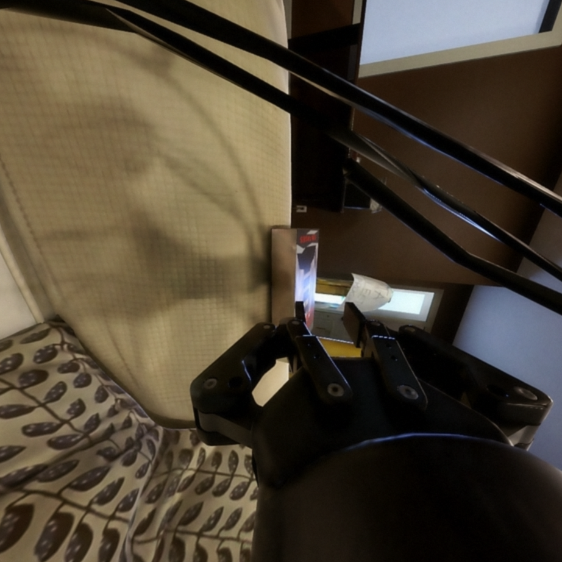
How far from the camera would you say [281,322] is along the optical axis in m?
0.133

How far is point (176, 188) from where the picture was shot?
0.166m

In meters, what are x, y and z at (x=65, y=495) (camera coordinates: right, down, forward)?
(-0.140, 0.140, 0.126)

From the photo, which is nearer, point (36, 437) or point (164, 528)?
point (36, 437)

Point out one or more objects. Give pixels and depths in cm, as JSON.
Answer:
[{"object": "white curved shell", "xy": [371, 293], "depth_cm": 96.8}]

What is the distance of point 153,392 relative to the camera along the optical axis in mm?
223

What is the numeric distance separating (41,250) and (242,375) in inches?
9.17

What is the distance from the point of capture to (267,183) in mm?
202

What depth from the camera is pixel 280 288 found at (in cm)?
22.3

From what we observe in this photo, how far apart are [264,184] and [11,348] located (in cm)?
26.2

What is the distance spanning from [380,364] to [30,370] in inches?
10.42

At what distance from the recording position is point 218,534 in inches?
6.91

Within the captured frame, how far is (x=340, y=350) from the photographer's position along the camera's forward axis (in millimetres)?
631

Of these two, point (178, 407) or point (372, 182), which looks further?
point (178, 407)

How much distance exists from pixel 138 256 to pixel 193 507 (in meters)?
0.248

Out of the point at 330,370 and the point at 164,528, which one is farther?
the point at 164,528

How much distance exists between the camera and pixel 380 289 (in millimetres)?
954

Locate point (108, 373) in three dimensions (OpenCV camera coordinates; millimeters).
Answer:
(-199, 108, 224)
